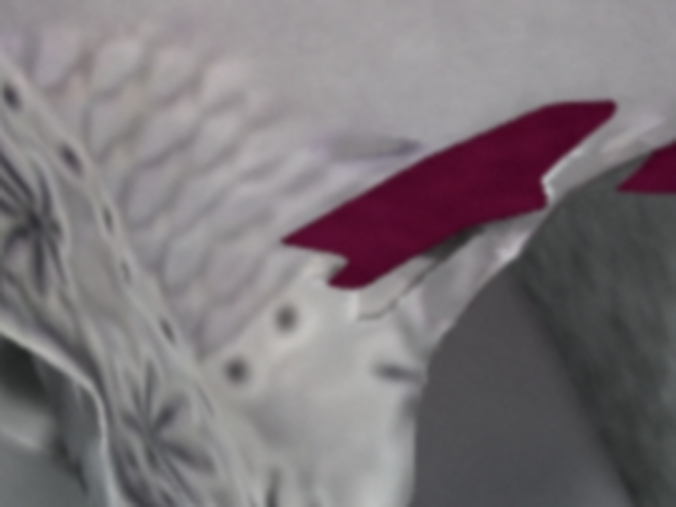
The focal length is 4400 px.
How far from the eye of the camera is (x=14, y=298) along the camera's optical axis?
7.991 feet

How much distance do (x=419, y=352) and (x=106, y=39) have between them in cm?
26.4

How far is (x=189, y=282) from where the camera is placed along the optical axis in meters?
2.254

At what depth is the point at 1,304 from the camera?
245.0cm

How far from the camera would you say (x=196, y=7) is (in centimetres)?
230.2

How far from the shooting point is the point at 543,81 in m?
2.264

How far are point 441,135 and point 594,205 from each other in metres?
0.160

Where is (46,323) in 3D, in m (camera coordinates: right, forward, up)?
(-0.160, 2.417, -0.039)

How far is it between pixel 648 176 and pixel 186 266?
241 millimetres

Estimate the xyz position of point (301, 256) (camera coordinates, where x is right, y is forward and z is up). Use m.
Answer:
(-0.018, 2.219, -0.002)

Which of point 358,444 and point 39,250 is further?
point 39,250

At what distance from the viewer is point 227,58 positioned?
7.522 feet

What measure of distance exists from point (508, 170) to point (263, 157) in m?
0.131

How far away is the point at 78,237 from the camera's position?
2349 millimetres

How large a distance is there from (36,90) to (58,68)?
0.018 m

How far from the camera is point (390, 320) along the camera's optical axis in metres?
2.193

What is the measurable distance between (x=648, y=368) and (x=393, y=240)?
0.861 ft

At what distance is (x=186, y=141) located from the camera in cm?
228.3

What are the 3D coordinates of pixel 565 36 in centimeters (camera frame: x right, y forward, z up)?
(11.8, 228.4, 11.2)
